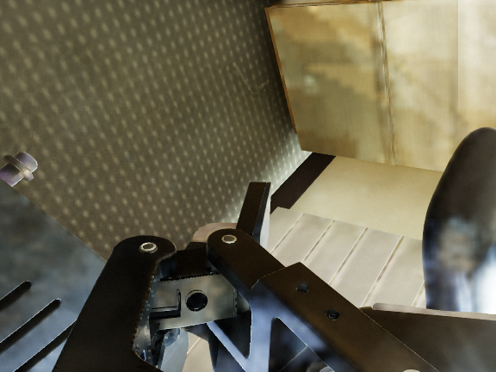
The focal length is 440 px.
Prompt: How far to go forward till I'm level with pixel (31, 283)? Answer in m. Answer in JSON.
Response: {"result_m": 0.062}

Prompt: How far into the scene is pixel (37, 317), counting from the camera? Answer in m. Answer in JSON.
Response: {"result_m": 0.288}

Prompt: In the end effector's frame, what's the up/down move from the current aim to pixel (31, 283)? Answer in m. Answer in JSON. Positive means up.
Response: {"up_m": -0.091}

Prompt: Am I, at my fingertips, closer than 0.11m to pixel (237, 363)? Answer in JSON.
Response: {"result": false}

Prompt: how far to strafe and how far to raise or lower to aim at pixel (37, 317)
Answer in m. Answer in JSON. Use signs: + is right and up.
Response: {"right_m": -0.206, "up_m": -0.121}

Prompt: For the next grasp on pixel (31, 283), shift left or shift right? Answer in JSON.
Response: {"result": "left"}

